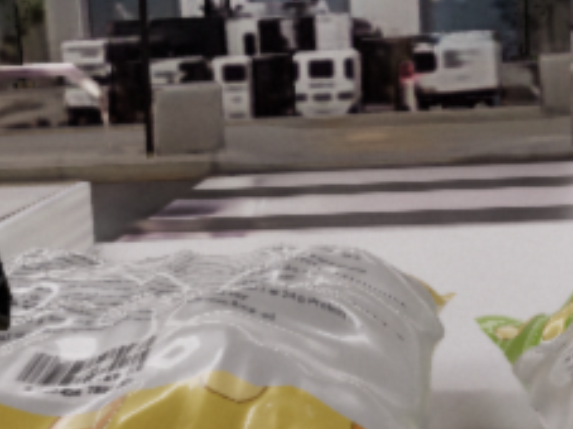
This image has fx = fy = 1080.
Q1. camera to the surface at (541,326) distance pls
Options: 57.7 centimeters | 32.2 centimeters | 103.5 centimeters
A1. 32.2 centimeters

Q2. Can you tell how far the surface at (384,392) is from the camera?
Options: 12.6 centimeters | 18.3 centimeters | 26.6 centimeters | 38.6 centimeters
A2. 26.6 centimeters

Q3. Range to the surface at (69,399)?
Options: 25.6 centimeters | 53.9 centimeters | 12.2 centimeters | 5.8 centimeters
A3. 25.6 centimeters

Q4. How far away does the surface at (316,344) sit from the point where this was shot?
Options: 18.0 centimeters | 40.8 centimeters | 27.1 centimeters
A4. 27.1 centimeters

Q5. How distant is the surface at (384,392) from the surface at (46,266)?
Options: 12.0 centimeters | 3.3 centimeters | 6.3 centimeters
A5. 12.0 centimeters

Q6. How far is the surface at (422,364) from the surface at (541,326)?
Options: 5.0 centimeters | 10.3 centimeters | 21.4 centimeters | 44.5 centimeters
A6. 5.0 centimeters

